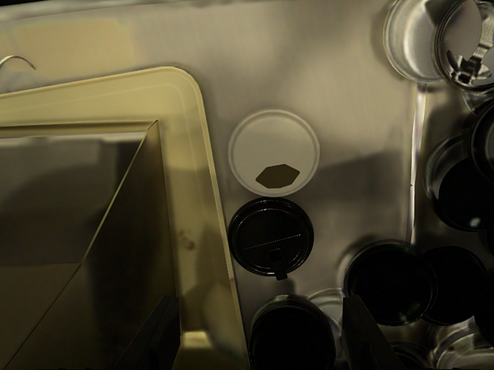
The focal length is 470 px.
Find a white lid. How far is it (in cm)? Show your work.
Location: (273, 156)
Edges: (227, 152), (319, 152)
Apparent size = 319 - 227 = 92 px
Physical size: about 9.0 cm
Distance = focal length * physical size / apparent size = 470 * 9.0 / 92 = 46.0 cm
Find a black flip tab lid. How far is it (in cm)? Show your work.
Location: (254, 226)
Edges: (229, 222), (311, 250)
Apparent size = sqrt((311 - 229)^2 + (250 - 222)^2) = 87 px
Physical size: about 9.0 cm
Distance = focal length * physical size / apparent size = 470 * 9.0 / 87 = 48.6 cm
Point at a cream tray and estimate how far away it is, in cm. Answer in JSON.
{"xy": [188, 203], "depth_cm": 46.3}
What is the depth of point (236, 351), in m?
0.517
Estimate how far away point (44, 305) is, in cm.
21.4
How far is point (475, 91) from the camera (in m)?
0.418
